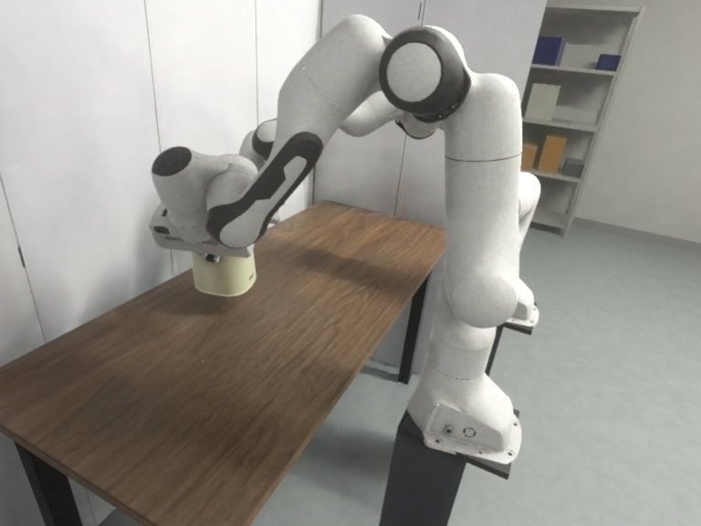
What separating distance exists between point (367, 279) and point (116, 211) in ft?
2.250

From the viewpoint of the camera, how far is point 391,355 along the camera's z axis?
2068 millimetres

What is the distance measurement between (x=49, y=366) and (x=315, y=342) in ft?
1.727

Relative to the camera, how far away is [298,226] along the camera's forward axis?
1585mm

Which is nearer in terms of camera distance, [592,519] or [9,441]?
[9,441]

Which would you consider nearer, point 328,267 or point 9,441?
point 9,441

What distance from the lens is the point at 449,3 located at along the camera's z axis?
141.0cm

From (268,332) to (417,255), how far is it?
64.6 centimetres

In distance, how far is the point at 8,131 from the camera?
79.6 cm

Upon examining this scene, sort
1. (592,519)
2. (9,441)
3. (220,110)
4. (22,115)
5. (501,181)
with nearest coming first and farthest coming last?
(501,181) → (22,115) → (9,441) → (220,110) → (592,519)

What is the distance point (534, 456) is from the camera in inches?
65.71

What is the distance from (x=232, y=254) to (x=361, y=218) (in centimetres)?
88.0

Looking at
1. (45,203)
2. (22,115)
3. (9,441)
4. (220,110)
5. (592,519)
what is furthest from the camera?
(592,519)

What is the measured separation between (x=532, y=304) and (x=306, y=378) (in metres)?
0.700

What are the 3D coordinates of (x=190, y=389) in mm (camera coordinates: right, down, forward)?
(-305, 241, 813)

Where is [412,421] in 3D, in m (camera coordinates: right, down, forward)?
(0.121, 0.311, 0.838)

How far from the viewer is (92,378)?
81.6 cm

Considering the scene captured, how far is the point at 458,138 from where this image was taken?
23.63 inches

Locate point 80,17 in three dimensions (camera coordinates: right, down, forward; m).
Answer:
(-0.544, -0.495, 0.862)

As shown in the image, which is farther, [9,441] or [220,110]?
[220,110]

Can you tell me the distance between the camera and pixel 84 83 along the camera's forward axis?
904mm

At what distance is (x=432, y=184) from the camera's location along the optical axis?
5.463 ft

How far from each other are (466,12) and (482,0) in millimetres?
55
